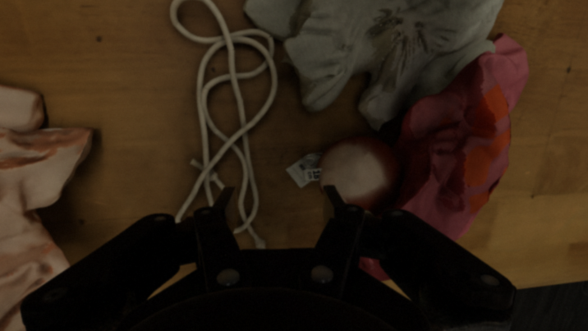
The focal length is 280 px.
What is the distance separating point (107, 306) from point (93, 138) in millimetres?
220

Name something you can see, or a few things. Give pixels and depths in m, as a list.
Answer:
- pink cloth [432,149]: 0.202 m
- thin white rope [221,40]: 0.240 m

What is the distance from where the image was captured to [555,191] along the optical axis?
362 mm

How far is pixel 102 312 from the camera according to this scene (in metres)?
0.081

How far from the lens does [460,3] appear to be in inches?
8.72

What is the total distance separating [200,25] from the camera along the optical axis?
240 millimetres

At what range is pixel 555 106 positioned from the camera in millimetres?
325

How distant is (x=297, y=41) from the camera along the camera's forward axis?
0.690 feet

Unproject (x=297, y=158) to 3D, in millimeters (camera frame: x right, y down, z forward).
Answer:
(4, -7, 290)

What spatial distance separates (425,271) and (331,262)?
4.2 cm

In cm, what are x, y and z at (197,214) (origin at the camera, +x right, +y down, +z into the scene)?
(-4.4, 2.2, 12.6)

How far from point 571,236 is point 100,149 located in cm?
58.8

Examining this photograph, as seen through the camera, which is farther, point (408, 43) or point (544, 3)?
point (544, 3)

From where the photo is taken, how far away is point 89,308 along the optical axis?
8.2cm

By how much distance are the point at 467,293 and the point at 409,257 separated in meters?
0.031

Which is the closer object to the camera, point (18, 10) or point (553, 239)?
point (18, 10)

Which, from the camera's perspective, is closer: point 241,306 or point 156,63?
point 241,306

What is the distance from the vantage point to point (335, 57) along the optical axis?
221 mm
